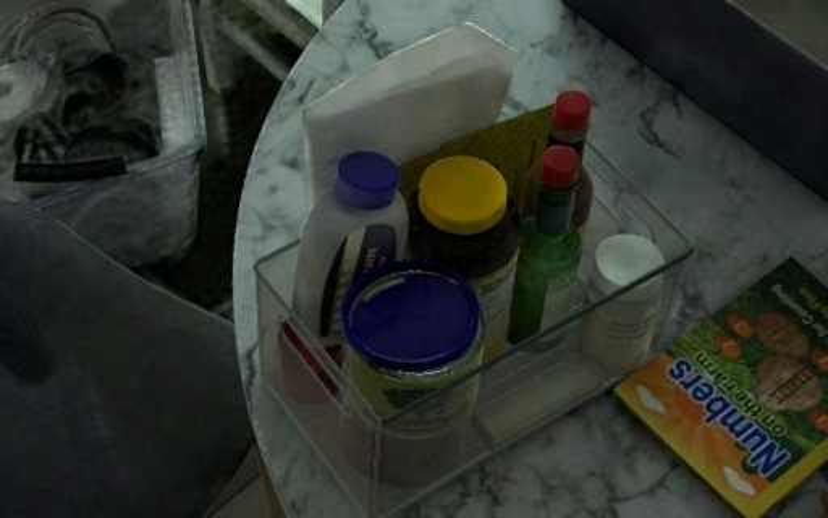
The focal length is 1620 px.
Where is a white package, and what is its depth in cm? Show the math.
Pixel: (461, 93)
Edge pixels: (304, 156), (517, 52)
Span in pixels = sqrt((517 - 304)^2 + (156 - 52)^2) = 237 px
Physical span: about 15.1 cm
Distance = focal length * physical span / span in pixels = 1620 * 15.1 / 237 = 103.2 cm
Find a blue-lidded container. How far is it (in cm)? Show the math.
Pixel: (429, 339)
Edge pixels: (341, 314), (480, 314)
Span in pixels = 480 - 341 = 139 px
Physical span: about 8.5 cm
Distance = focal length * physical span / span in pixels = 1620 * 8.5 / 139 = 99.1 cm
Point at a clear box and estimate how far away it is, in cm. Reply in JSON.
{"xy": [397, 455], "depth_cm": 100.0}
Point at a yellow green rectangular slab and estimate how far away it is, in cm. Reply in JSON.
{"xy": [743, 374], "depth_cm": 113.5}
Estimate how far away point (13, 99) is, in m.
2.032
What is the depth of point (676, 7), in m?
1.274
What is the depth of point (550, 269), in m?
1.068
